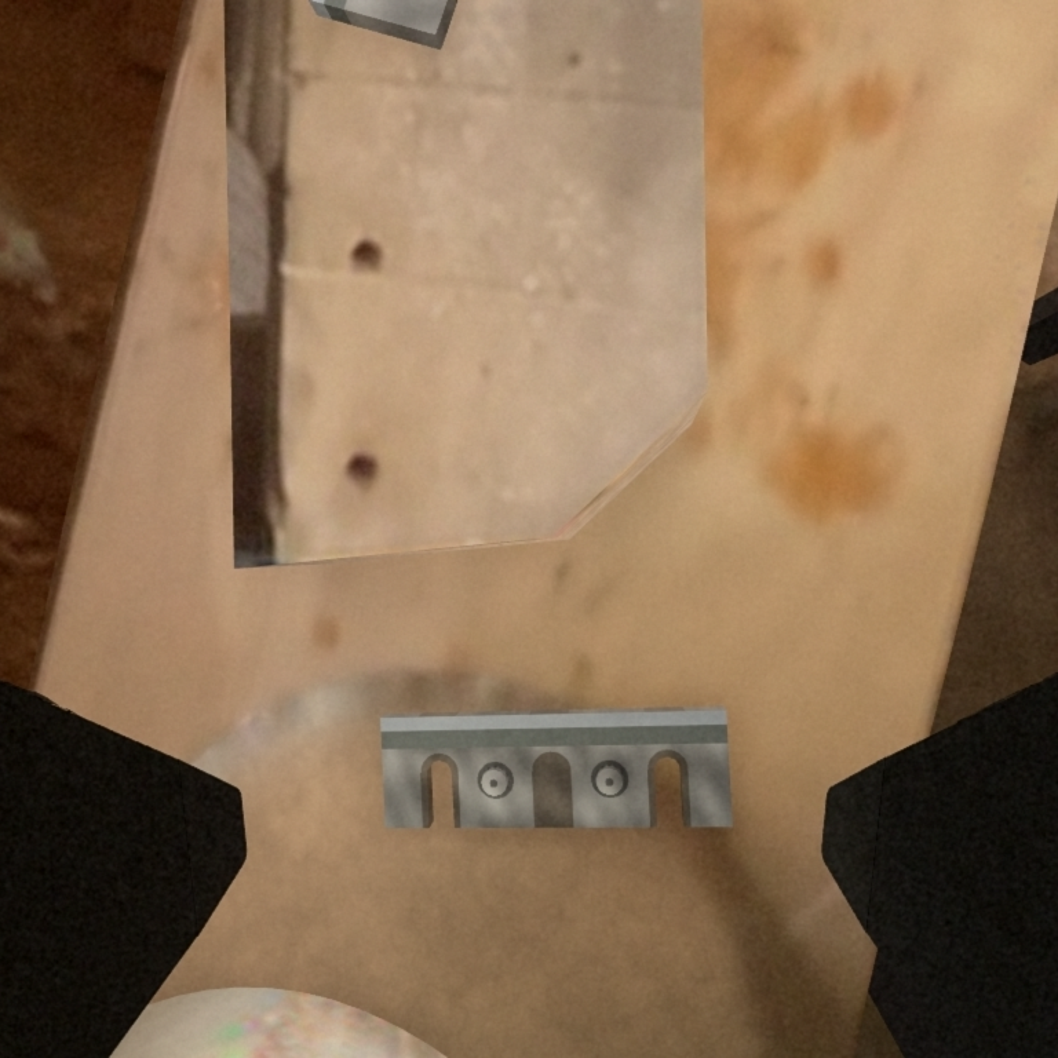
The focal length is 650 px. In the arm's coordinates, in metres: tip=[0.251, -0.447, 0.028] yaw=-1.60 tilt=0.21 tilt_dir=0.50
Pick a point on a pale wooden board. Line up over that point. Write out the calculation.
Pale wooden board: at (537, 288)
Spot straight below the gripper: (567, 677)
Error right in the image ≈ -0.003 m
Error up in the image ≈ 0.084 m
Image right, in the arm's axes = (cos(yaw), sin(yaw)) = (cos(-1.60), sin(-1.60)) = (-0.029, -1.000)
Image up, in the arm's axes = (-sin(yaw), cos(yaw)) = (1.000, -0.029)
Move = error right × image right + error up × image up = -0.003 × (-0.029, -1.000) + 0.084 × (1.000, -0.029) = (0.084, 0.001) m
Target = tip + move = (0.251, -0.447) + (0.084, 0.001) = (0.335, -0.446) m
Distance to move = √(0.084² + 0.001²) = 0.084 m
Lined up before moving (within 0.02 m)? 0.084 ≥ 0.02, so no
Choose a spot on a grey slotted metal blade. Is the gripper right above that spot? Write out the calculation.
Grey slotted metal blade: at (582, 780)
Spot straight below the gripper: (567, 677)
Error right in the image ≈ 0.004 m
Error up in the image ≈ -0.024 m
Image right, in the arm's axes = (cos(yaw), sin(yaw)) = (cos(-1.60), sin(-1.60)) = (-0.029, -1.000)
Image up, in the arm's axes = (-sin(yaw), cos(yaw)) = (1.000, -0.029)
Move = error right × image right + error up × image up = 0.004 × (-0.029, -1.000) + (-0.024) × (1.000, -0.029) = (-0.024, -0.003) m
Target = tip + move = (0.251, -0.447) + (-0.024, -0.003) = (0.227, -0.450) m
Distance to move = √((-0.024)² + (-0.003)²) = 0.024 m
Lined up (within 0.02 m)? 0.024 ≥ 0.02, so no
